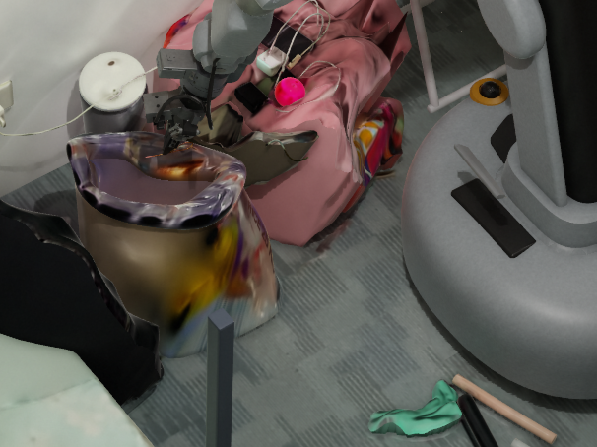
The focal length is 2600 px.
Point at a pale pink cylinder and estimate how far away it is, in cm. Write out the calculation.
Position in the image: (483, 394)
Edges: (453, 378), (554, 440)
Size in the image = √((554 - 453)² + (440 - 378)²) = 119 px
True size ≈ 21.1 cm
Depth = focal length · true size / size in the image = 2600 · 21.1 / 119 = 461.0 cm
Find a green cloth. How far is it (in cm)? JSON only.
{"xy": [431, 421], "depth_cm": 453.1}
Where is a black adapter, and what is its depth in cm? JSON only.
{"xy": [252, 95], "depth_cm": 464.8}
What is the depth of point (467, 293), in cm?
448.5
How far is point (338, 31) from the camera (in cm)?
473.7
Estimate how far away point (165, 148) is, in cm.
447.2
